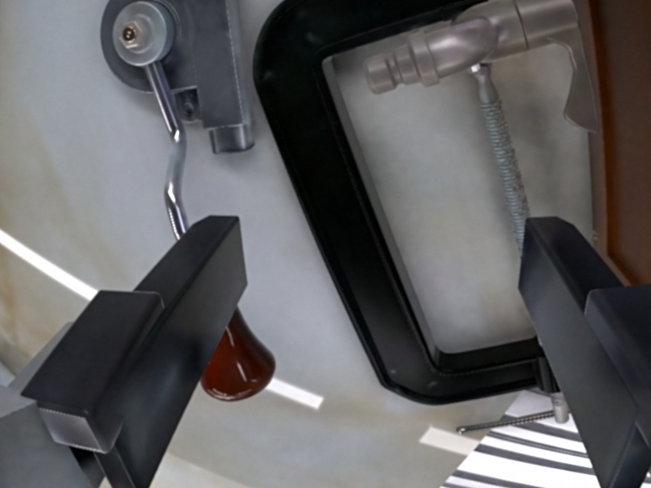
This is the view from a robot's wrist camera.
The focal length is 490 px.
> Check whether the grey mechanism at pixel (183, 17) sits less than 300mm away from the jaw tips. Write 1 for yes and 0 for no.
1
> The spot at (204, 450) is on the left or the right of the end effector?
Left
> How far in front of the end effector tip, along its axis, is the spot at (634, 19)?
~122mm
> My hand camera: how far up or down to the spot at (204, 450) from my aim?
305mm down
> Tell me how much farther the gripper must advance to line up with the spot at (204, 450).
~200mm
> From the end effector's own viewpoint, up or down to point at the spot at (634, 19)?
Up
> Would the gripper have to move left or right to meet the spot at (634, 19)?
Right
